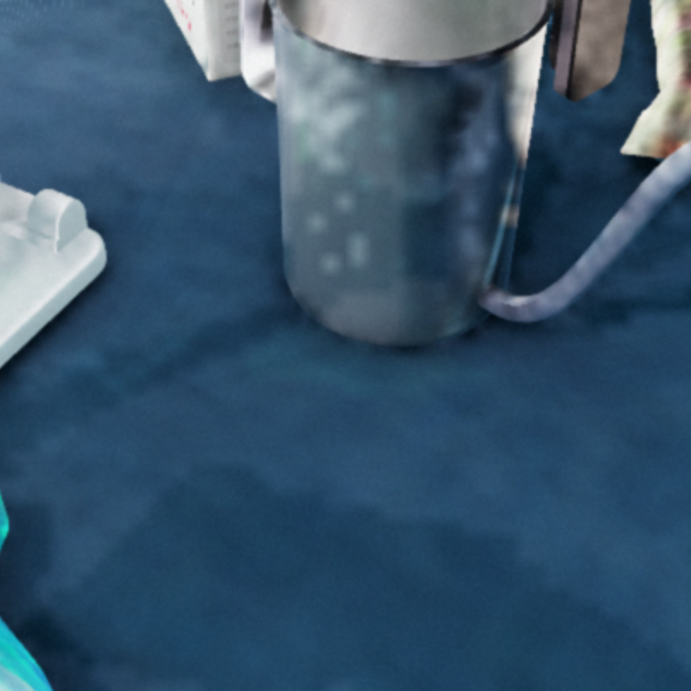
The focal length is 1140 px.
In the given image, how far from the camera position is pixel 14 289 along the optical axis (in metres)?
0.302

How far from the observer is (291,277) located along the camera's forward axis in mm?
306

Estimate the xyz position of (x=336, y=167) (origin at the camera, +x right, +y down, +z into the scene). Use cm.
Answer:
(-0.2, -4.2, 26.4)

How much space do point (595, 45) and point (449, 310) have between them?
0.105 metres

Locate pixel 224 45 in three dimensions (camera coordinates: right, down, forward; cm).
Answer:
(-4.1, -10.2, 38.4)

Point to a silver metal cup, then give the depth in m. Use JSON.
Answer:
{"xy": [408, 141], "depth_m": 0.253}

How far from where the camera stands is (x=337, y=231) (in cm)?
27.7

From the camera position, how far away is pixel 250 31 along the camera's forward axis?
1.006ft

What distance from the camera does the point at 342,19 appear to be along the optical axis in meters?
0.295

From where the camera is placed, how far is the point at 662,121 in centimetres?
34.4

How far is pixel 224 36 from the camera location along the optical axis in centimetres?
38.1

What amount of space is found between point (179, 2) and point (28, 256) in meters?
0.139

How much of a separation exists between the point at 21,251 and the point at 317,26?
103 mm

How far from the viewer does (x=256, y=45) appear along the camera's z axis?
0.312 m

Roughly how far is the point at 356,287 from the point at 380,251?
14 mm
